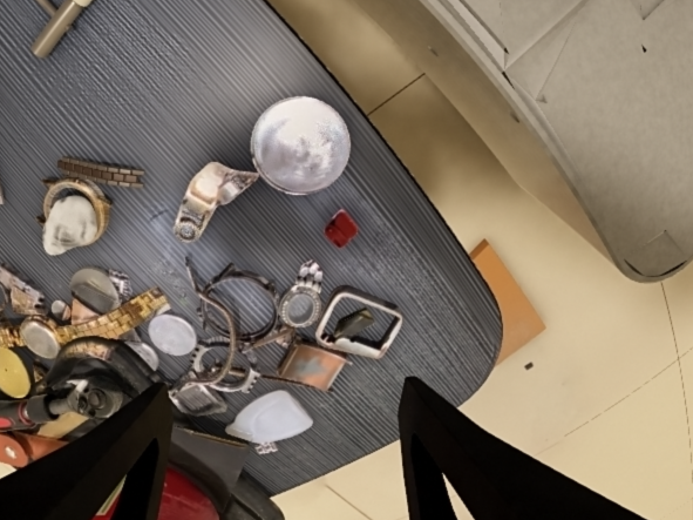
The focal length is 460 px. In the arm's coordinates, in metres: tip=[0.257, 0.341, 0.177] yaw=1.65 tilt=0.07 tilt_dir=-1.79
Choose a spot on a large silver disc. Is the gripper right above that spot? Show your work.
Large silver disc: at (301, 159)
Where the gripper would land: (307, 226)
Offset right in the image ≈ -0.002 m
Offset up in the image ≈ 0.034 m
Image right, in the arm's axes = (cos(yaw), sin(yaw)) = (cos(1.65), sin(1.65)) = (-0.079, 0.997)
Image up, in the arm's axes = (-sin(yaw), cos(yaw)) = (-0.997, -0.079)
Move = offset right · image right + offset up · image up = -0.002 · (-0.079, 0.997) + 0.034 · (-0.997, -0.079) = (-0.034, -0.005) m
Goal = tip + move = (0.257, 0.341) + (-0.034, -0.005) = (0.223, 0.336) m
Length of the move = √((-0.034)² + (-0.005)²) = 0.034 m
Lined up (within 0.02 m)? 0.034 ≥ 0.02, so no
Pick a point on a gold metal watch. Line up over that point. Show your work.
Gold metal watch: at (142, 310)
Where the gripper would land: (307, 226)
Offset right in the image ≈ -0.091 m
Offset up in the image ≈ -0.052 m
Image right, in the arm's axes = (cos(yaw), sin(yaw)) = (cos(1.65), sin(1.65)) = (-0.079, 0.997)
Image up, in the arm's axes = (-sin(yaw), cos(yaw)) = (-0.997, -0.079)
Move = offset right · image right + offset up · image up = -0.091 · (-0.079, 0.997) + (-0.052) · (-0.997, -0.079) = (0.059, -0.087) m
Goal = tip + move = (0.257, 0.341) + (0.059, -0.087) = (0.316, 0.254) m
Length of the move = √(0.059² + (-0.087)²) = 0.105 m
Lined up before the move (within 0.02 m)? 0.105 ≥ 0.02, so no
